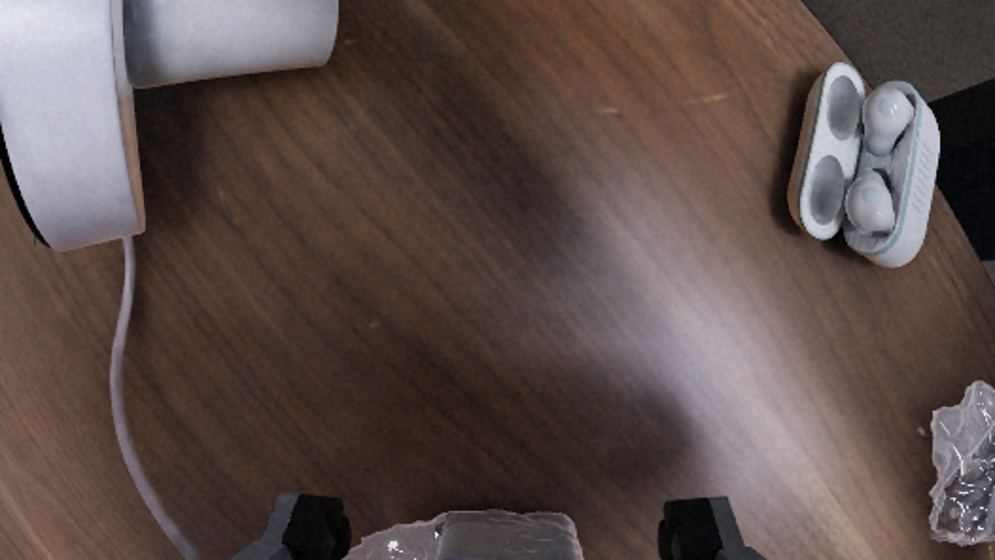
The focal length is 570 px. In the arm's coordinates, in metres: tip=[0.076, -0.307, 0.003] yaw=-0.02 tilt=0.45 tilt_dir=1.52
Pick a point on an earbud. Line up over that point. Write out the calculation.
Earbud: at (882, 122)
Where the gripper would land: (505, 450)
Offset right in the picture ≈ 0.117 m
Offset up in the picture ≈ 0.104 m
Picture right, in the arm's axes = (cos(yaw), sin(yaw)) = (cos(-0.02), sin(-0.02)) = (1.000, -0.020)
Picture up, in the arm's axes = (-sin(yaw), cos(yaw)) = (0.020, 1.000)
Move = offset right × picture right + offset up × picture up = 0.117 × (1.000, -0.020) + 0.104 × (0.020, 1.000) = (0.119, 0.102) m
New position = tip + move = (0.076, -0.307) + (0.119, 0.102) = (0.195, -0.205) m
Length of the move = √(0.119² + 0.102²) = 0.157 m
Lined up to begin with (within 0.02 m)? 0.157 ≥ 0.02, so no
